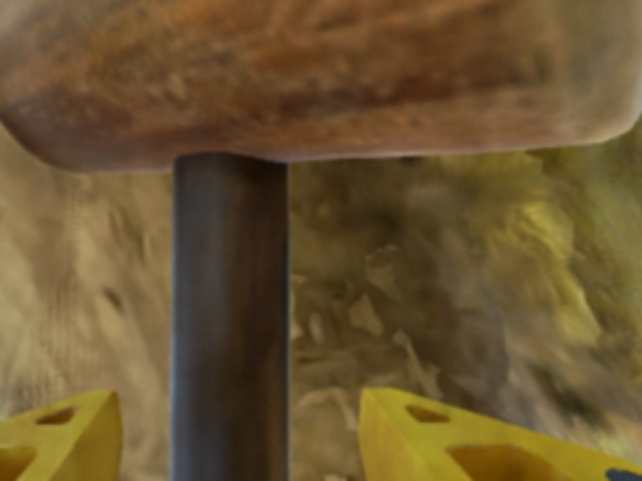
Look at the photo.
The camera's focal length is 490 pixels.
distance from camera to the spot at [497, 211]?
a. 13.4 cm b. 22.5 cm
a
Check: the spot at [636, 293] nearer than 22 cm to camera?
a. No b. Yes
b
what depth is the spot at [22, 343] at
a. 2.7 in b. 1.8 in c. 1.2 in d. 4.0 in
d
